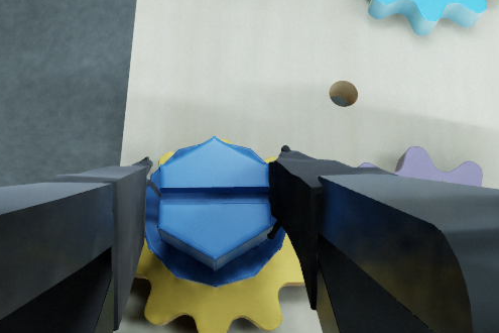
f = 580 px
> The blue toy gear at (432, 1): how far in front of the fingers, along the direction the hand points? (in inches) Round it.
3
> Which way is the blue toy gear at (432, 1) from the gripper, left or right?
right
